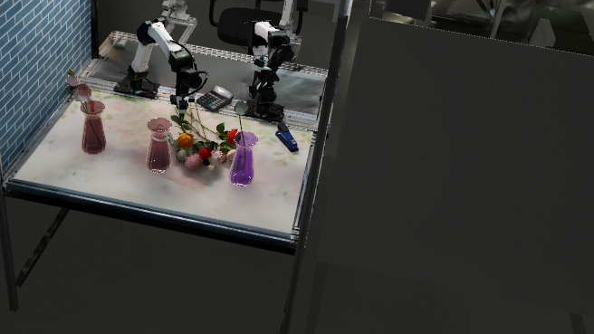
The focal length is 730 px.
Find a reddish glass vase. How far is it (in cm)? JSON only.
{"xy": [155, 150], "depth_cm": 291.1}
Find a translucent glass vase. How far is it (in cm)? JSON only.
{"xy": [96, 140], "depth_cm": 298.3}
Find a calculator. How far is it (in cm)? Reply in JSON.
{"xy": [215, 104], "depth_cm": 340.9}
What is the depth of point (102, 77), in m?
3.542
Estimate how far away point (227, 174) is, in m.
3.017
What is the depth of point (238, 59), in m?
3.837
